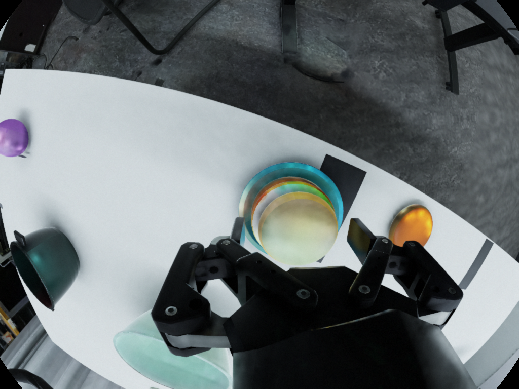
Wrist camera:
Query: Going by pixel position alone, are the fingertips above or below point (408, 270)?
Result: above
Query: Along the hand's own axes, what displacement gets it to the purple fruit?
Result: left: 38.7 cm, up: 10.0 cm and forward: 2.0 cm
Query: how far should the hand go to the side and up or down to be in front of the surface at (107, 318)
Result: left: 31.7 cm and down: 23.0 cm
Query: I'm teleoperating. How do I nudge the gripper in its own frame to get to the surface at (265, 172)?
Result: left: 2.7 cm, up: 3.9 cm and forward: 1.3 cm
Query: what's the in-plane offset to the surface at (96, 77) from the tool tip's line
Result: left: 21.6 cm and up: 15.2 cm
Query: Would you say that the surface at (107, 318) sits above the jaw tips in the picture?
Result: no
